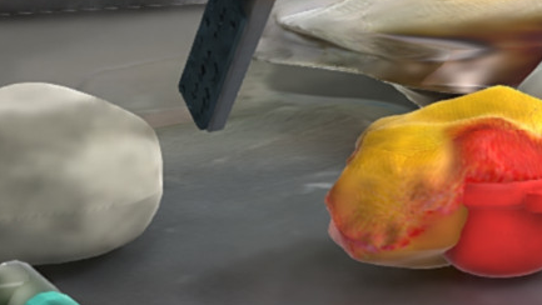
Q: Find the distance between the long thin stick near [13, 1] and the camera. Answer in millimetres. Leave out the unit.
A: 1538
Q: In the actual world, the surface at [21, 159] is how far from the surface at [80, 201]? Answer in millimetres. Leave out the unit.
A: 21
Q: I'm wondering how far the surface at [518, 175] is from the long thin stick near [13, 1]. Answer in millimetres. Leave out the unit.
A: 424
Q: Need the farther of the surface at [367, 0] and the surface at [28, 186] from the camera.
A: surface at [367, 0]
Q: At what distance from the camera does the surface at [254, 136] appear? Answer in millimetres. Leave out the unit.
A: 1342
